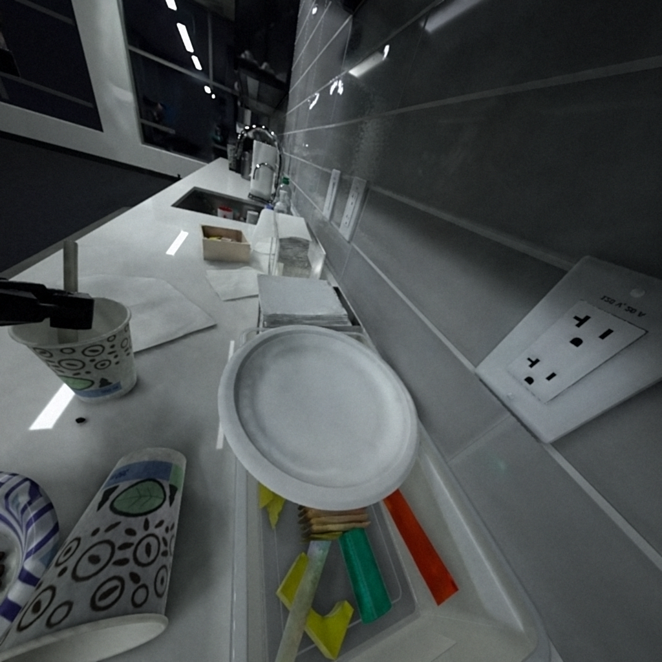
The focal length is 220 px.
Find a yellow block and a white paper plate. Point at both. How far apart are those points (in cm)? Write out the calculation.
Yellow block: at (335, 626), depth ≈ 17.6 cm
White paper plate: at (327, 454), depth ≈ 21.2 cm
Gap across the image ≈ 11.8 cm
Depth gap = 21.2 − 17.6 = 3.6 cm
Distance = √(gap across the image² + depth gap²) = √(11.8² + 3.6²) = 12.3 cm
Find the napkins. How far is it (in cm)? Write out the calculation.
Pixel: (324, 305)
Edge pixels: (259, 297), (339, 301)
Apparent span = √((339 − 259)² + (301 − 297)²) = 80 px
Actual span ≈ 14.1 cm
Distance = focal length × actual span / apparent span = 220 × 14.1 / 80 = 38.8 cm
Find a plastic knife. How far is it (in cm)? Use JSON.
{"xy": [72, 285], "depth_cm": 23.9}
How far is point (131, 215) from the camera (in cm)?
76.0
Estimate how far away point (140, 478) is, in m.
0.189
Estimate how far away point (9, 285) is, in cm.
16.5
